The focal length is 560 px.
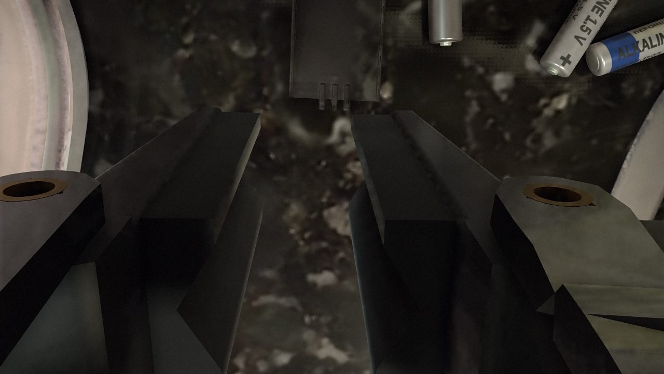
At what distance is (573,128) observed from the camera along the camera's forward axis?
7.35 inches

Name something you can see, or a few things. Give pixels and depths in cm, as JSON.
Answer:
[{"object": "black battery cover", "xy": [334, 49], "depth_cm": 17.8}, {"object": "silver battery", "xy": [439, 26], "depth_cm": 17.0}]

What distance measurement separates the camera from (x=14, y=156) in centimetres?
14.6

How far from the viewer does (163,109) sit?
7.13 inches

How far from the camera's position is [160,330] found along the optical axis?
0.200 ft

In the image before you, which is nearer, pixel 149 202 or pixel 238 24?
pixel 149 202

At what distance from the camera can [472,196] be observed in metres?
0.062

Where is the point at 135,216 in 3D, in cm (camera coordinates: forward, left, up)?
(5.6, 2.0, -0.3)

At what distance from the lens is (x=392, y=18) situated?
0.586ft

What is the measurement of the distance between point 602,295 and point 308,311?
0.552 ft

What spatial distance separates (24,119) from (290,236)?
0.286ft

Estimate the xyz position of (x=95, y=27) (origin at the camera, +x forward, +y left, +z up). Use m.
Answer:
(0.176, 0.075, 0.050)

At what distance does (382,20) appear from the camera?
17.6cm

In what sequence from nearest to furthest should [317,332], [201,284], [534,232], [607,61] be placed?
[534,232], [201,284], [607,61], [317,332]

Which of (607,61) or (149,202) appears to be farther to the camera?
(607,61)

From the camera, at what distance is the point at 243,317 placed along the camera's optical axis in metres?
0.195

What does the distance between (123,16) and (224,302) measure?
13.4 centimetres

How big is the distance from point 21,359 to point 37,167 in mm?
115
